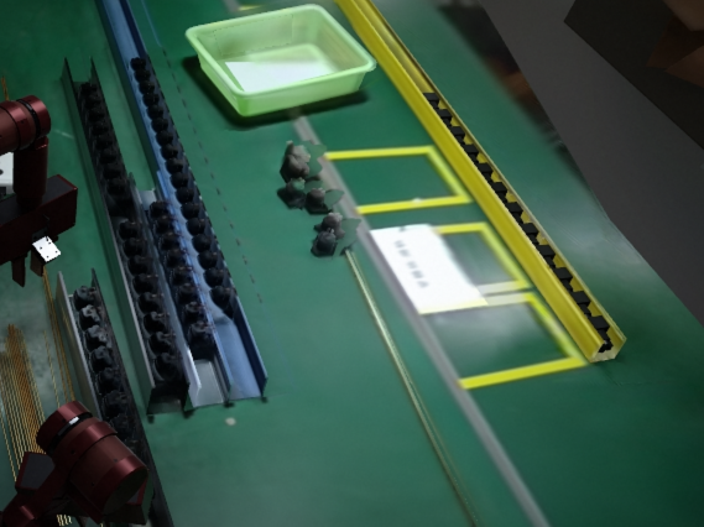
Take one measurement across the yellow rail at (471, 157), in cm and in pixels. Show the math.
Actual span ≈ 7.9 cm
Edges: (454, 171), (483, 149)
Apparent span = √((483 - 454)² + (171 - 149)²) = 36 px
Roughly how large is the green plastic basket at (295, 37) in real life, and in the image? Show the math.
Actual span ≈ 35.8 cm
Edges: (206, 75), (356, 40)
Apparent span = √((356 - 206)² + (75 - 40)²) = 154 px
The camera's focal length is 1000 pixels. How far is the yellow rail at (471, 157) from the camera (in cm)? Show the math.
Depth = focal length × actual span / apparent span = 1000 × 7.9 / 36 = 219.4 cm
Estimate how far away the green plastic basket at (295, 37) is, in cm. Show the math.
Depth = focal length × actual span / apparent span = 1000 × 35.8 / 154 = 232.5 cm
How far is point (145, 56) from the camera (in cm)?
215.5
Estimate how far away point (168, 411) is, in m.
1.51
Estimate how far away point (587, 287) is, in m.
1.88
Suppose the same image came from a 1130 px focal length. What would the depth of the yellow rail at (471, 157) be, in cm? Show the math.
Depth = focal length × actual span / apparent span = 1130 × 7.9 / 36 = 248.0 cm
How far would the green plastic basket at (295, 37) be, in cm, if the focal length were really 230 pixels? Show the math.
Depth = focal length × actual span / apparent span = 230 × 35.8 / 154 = 53.5 cm
